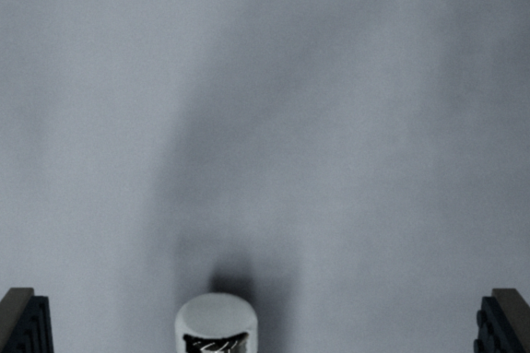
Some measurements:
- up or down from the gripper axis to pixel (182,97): up
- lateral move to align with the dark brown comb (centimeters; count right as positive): -1.3
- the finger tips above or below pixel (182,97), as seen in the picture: below
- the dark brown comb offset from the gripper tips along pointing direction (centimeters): 0.8
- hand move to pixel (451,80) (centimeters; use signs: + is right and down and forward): [4.0, -3.9, 2.4]
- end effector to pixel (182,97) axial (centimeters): 2.5
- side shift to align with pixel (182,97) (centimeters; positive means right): -1.7
